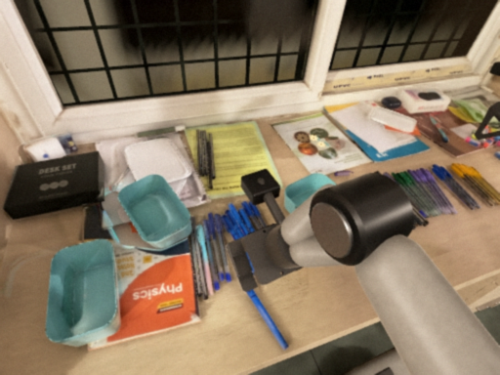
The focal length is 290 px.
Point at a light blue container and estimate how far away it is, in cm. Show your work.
Position in the image: (174, 221)
Endpoints: (137, 179), (175, 242)
Size in pixels = sqrt((175 - 137)^2 + (242 - 179)^2) = 74 px
Real size ≈ 15.0 cm
Depth = focal length * real size / size in pixels = 290 * 15.0 / 74 = 58.8 cm
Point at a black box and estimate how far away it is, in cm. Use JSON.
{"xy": [79, 188], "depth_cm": 59.1}
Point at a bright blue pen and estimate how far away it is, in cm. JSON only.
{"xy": [271, 323], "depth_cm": 46.3}
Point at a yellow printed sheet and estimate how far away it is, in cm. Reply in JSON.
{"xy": [244, 145], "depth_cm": 78.7}
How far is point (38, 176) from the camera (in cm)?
61.6
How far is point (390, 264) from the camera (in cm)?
20.3
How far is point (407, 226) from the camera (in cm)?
22.2
